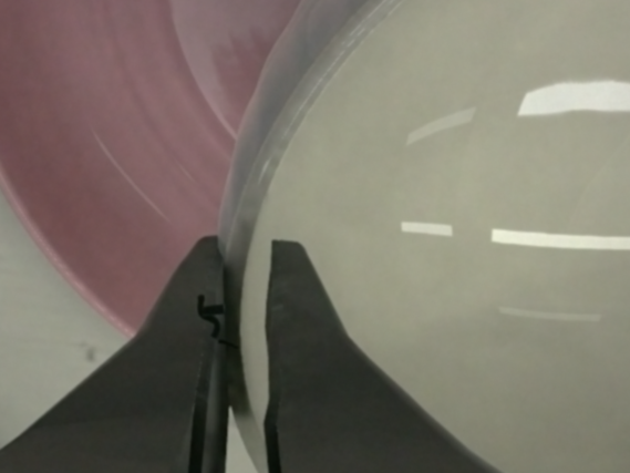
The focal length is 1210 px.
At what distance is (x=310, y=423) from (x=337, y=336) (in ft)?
0.07

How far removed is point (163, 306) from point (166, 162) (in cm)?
11.6

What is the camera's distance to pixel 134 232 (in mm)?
230

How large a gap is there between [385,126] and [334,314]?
7.1 cm

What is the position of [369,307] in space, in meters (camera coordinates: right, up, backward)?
(0.008, -0.011, -0.190)

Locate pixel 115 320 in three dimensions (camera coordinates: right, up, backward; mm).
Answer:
(-37, -16, -222)

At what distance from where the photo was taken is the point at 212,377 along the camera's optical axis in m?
0.10

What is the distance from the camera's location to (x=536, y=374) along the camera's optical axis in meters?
0.20

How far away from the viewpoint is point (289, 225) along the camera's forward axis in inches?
6.84

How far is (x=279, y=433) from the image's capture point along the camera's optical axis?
87mm

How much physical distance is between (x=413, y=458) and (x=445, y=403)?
0.377ft

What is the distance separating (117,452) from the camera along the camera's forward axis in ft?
0.26

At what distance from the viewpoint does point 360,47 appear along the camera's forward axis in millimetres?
170

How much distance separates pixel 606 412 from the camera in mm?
201

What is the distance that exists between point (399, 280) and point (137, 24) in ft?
0.22

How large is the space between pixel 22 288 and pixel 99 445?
0.575 feet

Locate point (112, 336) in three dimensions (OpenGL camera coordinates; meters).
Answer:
(-0.044, -0.022, -0.260)

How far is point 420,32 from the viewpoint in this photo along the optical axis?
176 mm
